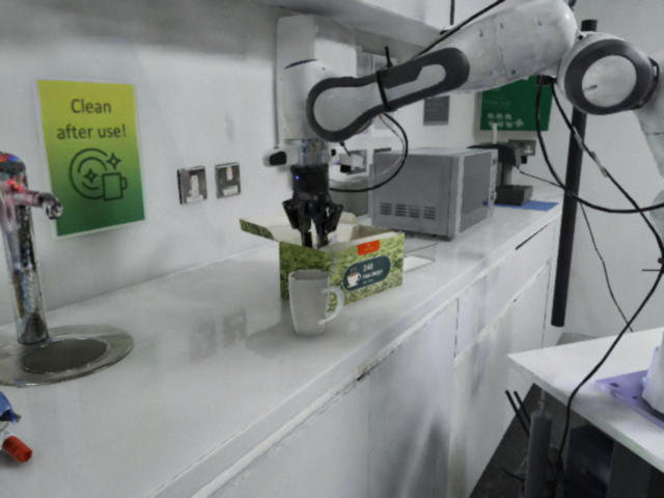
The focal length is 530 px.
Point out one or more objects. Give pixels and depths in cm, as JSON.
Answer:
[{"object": "white mug", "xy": [313, 311], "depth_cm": 89.3}, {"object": "base cabinet door", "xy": [476, 410], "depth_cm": 157.4}, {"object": "drawer", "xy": [471, 307], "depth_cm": 138.1}]

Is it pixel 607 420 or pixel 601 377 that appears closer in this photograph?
pixel 607 420

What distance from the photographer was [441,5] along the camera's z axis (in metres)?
1.661

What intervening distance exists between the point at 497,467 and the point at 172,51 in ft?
5.815

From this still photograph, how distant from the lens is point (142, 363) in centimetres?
81.0

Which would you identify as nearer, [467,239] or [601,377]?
[601,377]

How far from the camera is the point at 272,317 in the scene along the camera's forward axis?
99.4 cm

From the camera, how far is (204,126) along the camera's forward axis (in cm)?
128.5

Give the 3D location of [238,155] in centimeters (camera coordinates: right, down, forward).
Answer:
(-24.8, -24.8, 139.5)

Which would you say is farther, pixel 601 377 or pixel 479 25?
pixel 601 377

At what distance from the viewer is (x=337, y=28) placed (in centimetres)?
148.3

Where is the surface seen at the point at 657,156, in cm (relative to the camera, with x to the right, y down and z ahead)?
(50.9, -14.5, 82.7)

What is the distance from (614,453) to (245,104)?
114.5 cm

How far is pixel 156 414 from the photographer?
0.671 m

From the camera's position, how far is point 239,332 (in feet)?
3.042

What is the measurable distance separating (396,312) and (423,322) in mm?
163

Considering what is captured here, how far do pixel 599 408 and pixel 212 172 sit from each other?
991 millimetres

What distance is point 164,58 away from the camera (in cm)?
116.0
